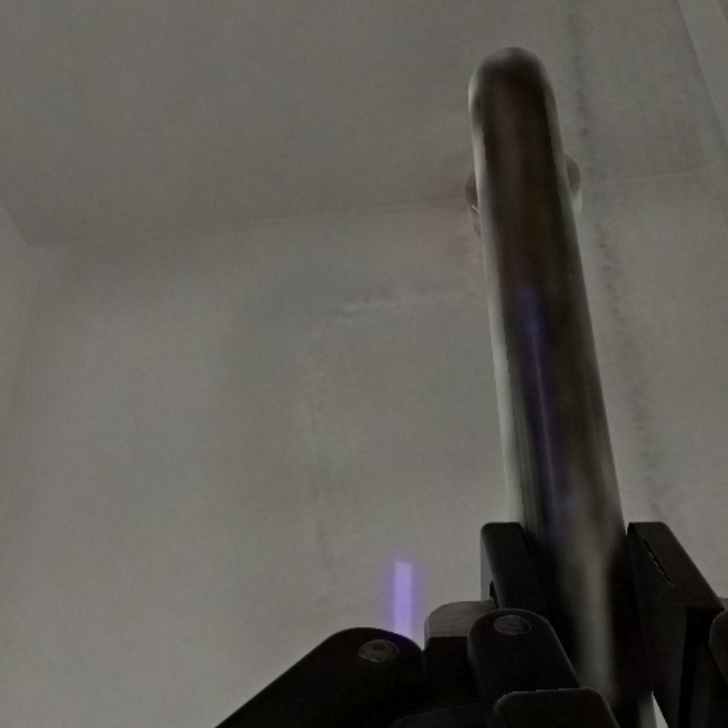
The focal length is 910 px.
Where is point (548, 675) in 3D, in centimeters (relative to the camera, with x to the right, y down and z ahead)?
(2.3, 3.8, 10.6)

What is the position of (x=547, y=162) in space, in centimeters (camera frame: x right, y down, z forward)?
(4.1, -4.3, 20.6)

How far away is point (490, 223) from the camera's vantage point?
0.666ft

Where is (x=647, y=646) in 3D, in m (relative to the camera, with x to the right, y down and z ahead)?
(0.048, 0.048, 0.148)

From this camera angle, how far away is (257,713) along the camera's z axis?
0.331 ft

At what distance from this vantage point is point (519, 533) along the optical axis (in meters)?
0.156

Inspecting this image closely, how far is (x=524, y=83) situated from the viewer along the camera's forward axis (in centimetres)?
22.0

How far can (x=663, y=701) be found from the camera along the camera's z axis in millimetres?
138

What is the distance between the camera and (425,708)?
0.112 metres

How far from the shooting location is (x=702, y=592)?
13.2 cm

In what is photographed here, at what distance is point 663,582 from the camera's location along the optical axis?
5.43 inches

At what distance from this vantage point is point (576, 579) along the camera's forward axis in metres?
0.150
